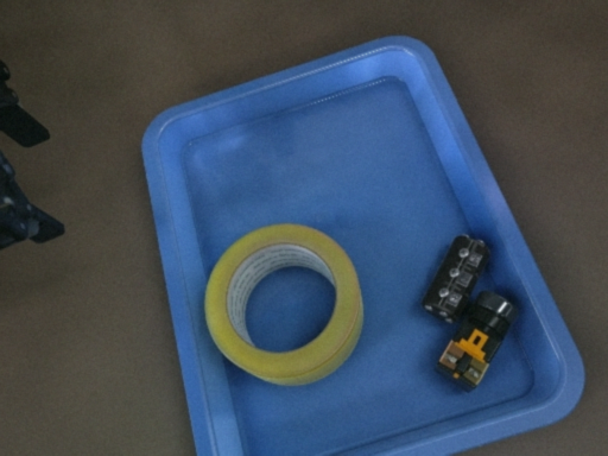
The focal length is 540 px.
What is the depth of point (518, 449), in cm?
36.9
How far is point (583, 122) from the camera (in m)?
0.452
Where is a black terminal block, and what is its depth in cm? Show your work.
Pixel: (447, 289)
Edge pixels: (435, 317), (475, 239)
Apparent size = sqrt((475 - 435)^2 + (317 - 239)^2) = 88 px
Physical size: about 6.4 cm
Distance from the camera = focal length * physical size / apparent size = 540 * 6.4 / 88 = 39.3 cm
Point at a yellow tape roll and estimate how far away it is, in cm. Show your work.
Pixel: (314, 360)
Edge pixels: (214, 267), (358, 339)
Apparent size = sqrt((358 - 214)^2 + (339 - 267)^2) = 161 px
Physical size: about 11.6 cm
Distance from the camera = focal length * physical size / apparent size = 540 * 11.6 / 161 = 38.9 cm
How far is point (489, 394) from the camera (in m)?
0.380
